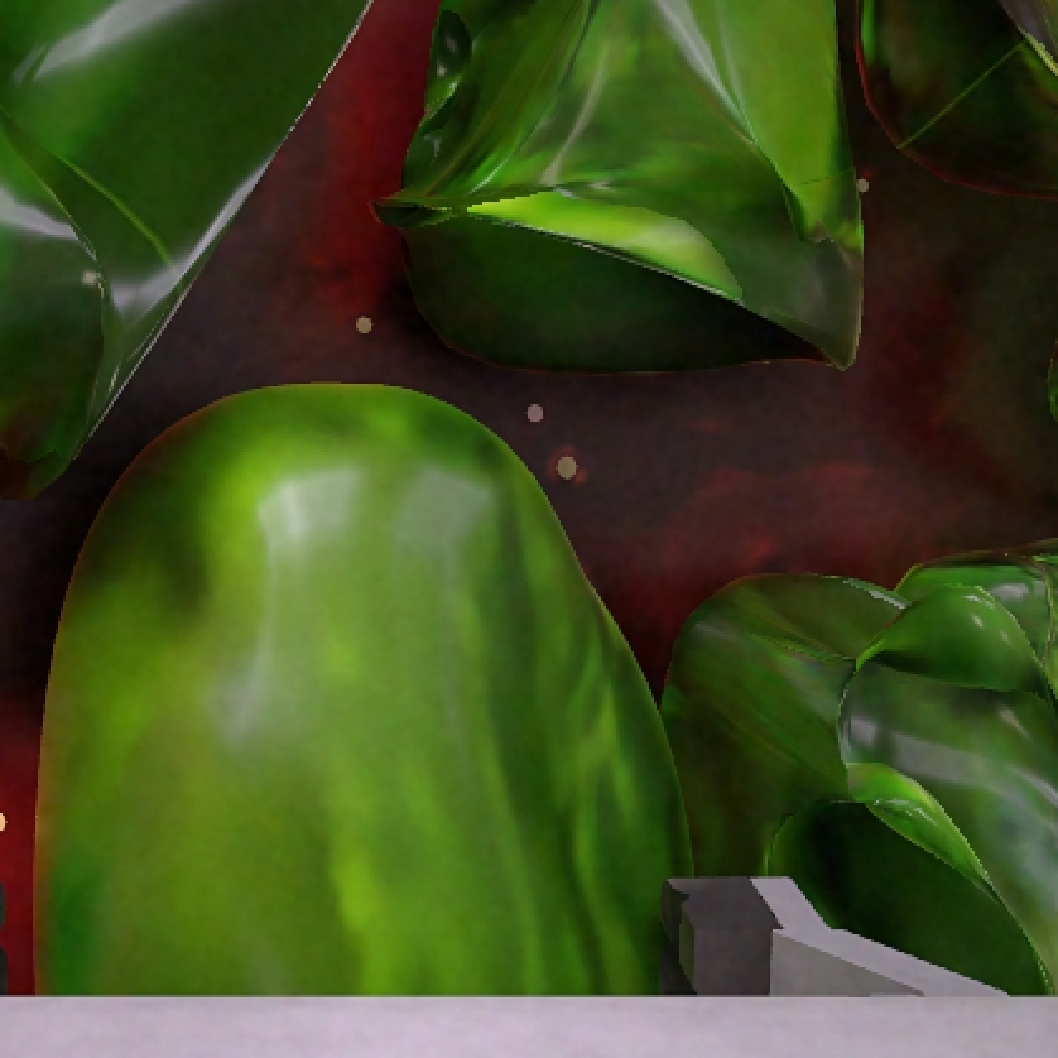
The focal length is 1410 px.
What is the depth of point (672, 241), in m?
0.177
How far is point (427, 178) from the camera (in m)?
0.197
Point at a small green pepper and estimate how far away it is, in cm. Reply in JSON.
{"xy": [627, 243], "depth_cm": 17.4}
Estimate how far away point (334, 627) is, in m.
0.149
